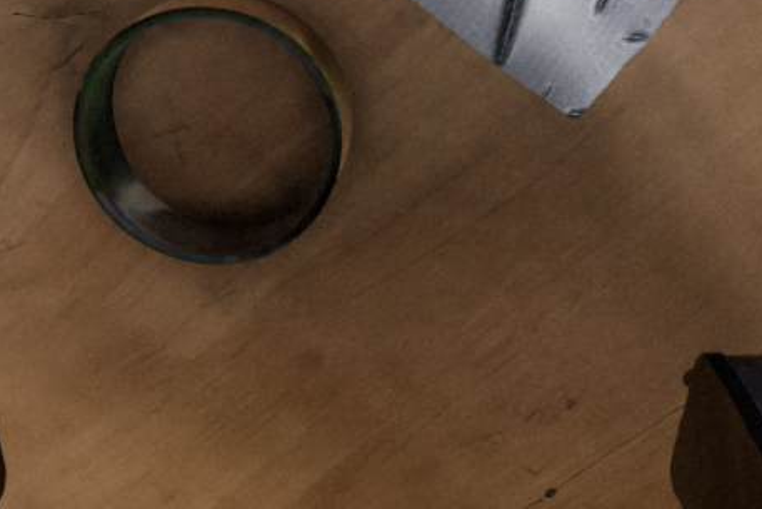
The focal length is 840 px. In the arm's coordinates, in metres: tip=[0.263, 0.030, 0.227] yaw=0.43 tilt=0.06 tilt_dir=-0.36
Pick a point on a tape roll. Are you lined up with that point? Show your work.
Tape roll: pixel (122, 186)
Where the gripper would land: (334, 40)
Gap right in the picture ≈ -0.069 m
Gap up in the picture ≈ -0.043 m
Picture right, in the arm's axes = (cos(yaw), sin(yaw)) = (cos(0.43), sin(0.43)) = (0.909, 0.417)
Picture up, in the arm's axes = (-sin(yaw), cos(yaw)) = (-0.417, 0.909)
Move = gap right × picture right + gap up × picture up = -0.069 × (0.909, 0.417) + (-0.043) × (-0.417, 0.909) = (-0.045, -0.068) m
New position = tip + move = (0.263, 0.030) + (-0.045, -0.068) = (0.218, -0.038) m
Length of the move = √((-0.045)² + (-0.068)²) = 0.082 m
Lined up (within 0.02 m)? 0.082 ≥ 0.02, so no
